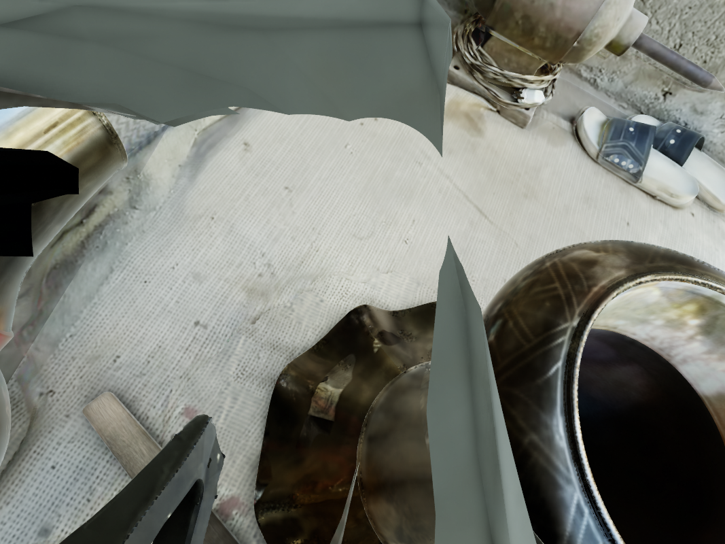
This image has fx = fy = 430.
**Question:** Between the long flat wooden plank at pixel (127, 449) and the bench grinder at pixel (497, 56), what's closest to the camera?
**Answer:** It looks like the long flat wooden plank is nearer.

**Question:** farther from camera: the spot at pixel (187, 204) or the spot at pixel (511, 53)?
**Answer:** The spot at pixel (511, 53) is more distant.

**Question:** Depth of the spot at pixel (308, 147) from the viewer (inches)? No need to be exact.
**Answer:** The camera is 24 inches from the spot at pixel (308, 147).

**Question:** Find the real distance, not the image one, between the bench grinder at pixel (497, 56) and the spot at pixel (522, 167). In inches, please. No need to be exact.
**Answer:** Best guess: 7 inches.

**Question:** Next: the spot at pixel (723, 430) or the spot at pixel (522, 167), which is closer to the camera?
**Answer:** The spot at pixel (723, 430) is the nearer one.

